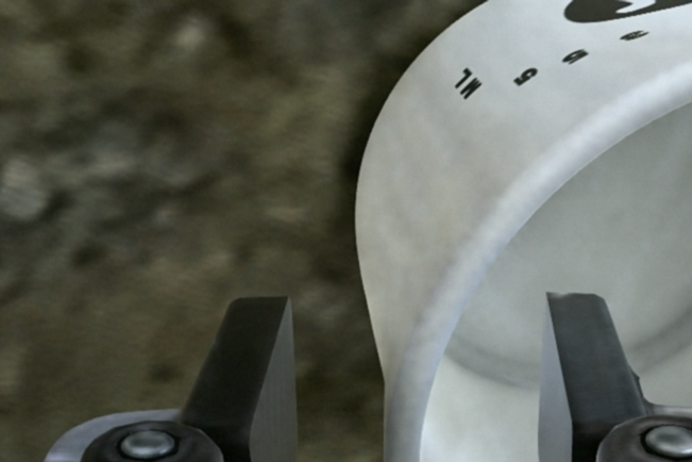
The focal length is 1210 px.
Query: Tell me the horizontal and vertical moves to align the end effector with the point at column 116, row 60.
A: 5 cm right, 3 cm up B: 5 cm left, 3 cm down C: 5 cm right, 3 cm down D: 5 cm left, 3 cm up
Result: D
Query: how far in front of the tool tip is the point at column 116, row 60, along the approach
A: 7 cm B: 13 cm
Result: A
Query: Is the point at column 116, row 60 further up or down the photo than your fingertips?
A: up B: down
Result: A
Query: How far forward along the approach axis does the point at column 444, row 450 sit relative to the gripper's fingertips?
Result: 3 cm.
